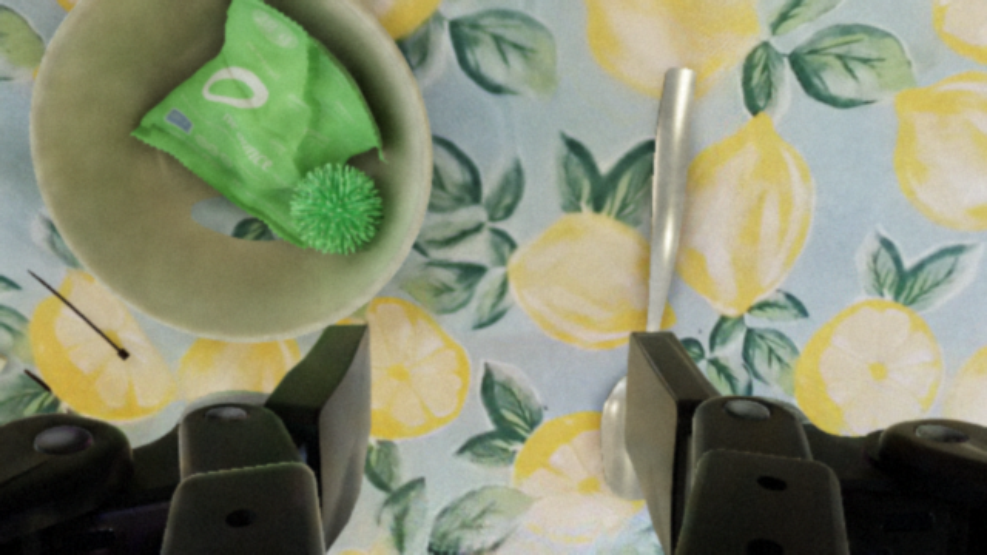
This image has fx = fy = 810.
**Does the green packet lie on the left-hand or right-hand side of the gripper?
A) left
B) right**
A)

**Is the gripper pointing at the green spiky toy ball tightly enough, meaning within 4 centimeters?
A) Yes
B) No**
B)

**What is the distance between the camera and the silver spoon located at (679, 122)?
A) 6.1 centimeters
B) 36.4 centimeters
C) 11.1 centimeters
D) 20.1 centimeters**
B)

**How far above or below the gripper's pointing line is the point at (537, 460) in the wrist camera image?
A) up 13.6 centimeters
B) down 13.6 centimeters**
B)

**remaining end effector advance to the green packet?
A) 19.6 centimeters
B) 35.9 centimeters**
A)

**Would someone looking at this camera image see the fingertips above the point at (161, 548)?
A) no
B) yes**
B)

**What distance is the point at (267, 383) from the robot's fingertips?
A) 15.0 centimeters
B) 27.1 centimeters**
B)

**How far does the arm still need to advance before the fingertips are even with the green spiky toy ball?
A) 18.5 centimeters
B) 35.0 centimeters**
A)

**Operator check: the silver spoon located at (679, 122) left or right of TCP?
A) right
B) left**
A)

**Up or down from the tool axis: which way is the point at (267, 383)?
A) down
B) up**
A)

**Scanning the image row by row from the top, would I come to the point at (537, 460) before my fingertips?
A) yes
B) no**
B)

